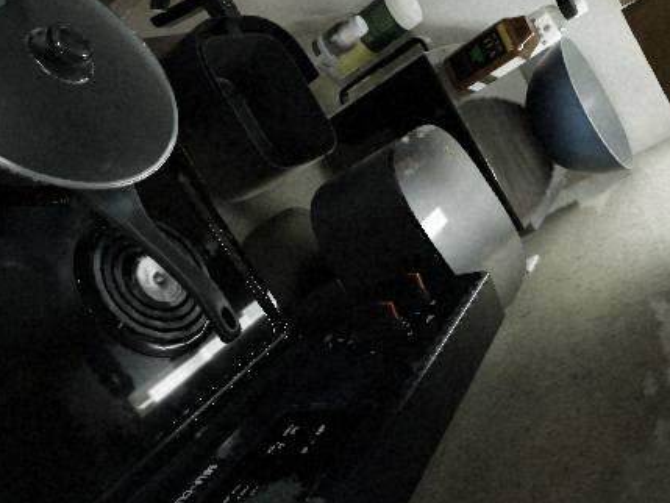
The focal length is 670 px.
**Question:** How far does pixel (306, 175) lie from the point of view of this shot?
**Answer:** 1175 millimeters.

**Question:** I'd like the distance from the camera to the fryer basket at (274, 110).
**Answer:** 1092 millimeters.

**Question:** What's the camera's distance to the brown bottle at (481, 52)?
**Answer:** 1038 millimeters.

**Question:** What's the distance to the cookware at (8, 77) from the camera position?
**Answer:** 623 millimeters.

**Question:** Along the viewing direction, how far away is the large dark blue bowl at (561, 122)?
**Answer:** 1207 millimeters.

**Question:** What's the camera's distance to the white cylindrical container at (331, 46)?
**Answer:** 1136 millimeters.

**Question:** Hey, which is nearer the camera, pixel (478, 119) or pixel (419, 327)?
**Answer:** Pixel (419, 327).

